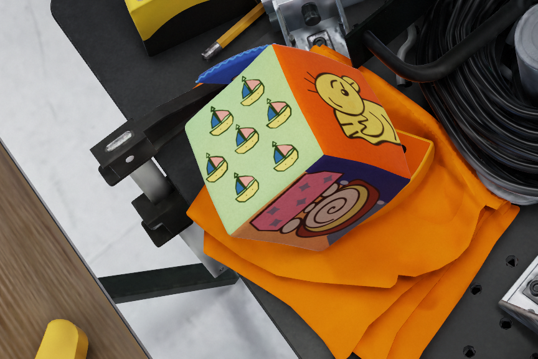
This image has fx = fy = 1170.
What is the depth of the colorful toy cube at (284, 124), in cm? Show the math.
Physical size ≈ 11.7 cm
Edges: (249, 49), (338, 239)
Size in the image = sqrt((338 - 249)^2 + (239 - 49)^2) = 210 px
Depth = focal length * physical size / size in the image = 1170 * 11.7 / 210 = 65.2 cm
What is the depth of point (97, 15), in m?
0.810
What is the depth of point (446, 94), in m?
0.666
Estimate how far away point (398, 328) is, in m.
0.654
